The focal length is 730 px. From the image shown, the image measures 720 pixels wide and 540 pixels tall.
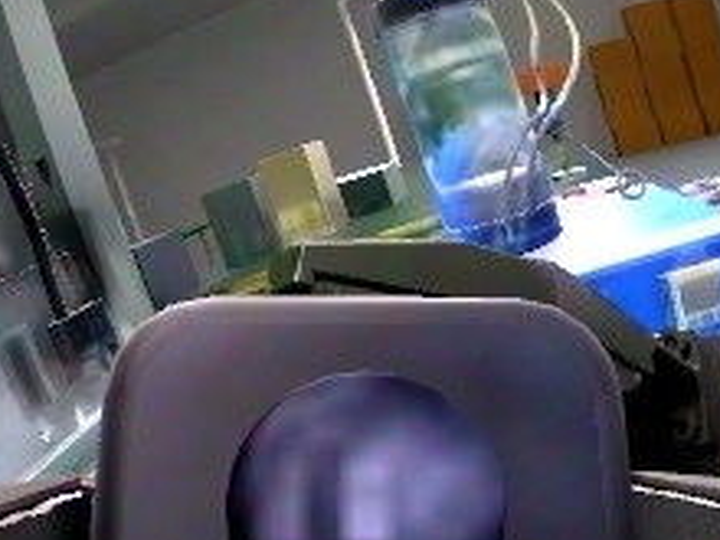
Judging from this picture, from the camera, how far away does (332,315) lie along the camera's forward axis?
0.214 feet

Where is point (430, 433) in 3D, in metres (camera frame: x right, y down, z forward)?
(0.006, 0.013, 0.059)

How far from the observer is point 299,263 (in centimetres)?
7.0

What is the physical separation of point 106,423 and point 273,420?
0.01 metres

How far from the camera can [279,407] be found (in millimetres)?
60

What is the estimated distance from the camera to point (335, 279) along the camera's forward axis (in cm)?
7.1

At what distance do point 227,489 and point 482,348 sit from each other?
0.082ft

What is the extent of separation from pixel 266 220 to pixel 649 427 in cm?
106.4

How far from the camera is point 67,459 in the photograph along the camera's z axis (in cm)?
65.7

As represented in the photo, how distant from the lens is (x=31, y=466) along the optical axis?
643 mm

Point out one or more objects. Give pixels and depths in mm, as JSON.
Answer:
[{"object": "clear bottle", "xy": [466, 83], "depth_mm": 427}, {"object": "watch case", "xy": [328, 525], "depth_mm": 55}]

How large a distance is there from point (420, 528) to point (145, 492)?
0.02 meters

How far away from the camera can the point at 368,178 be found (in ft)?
4.16

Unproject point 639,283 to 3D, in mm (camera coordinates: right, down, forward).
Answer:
(152, 4, 381)

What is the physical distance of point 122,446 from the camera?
0.06 metres
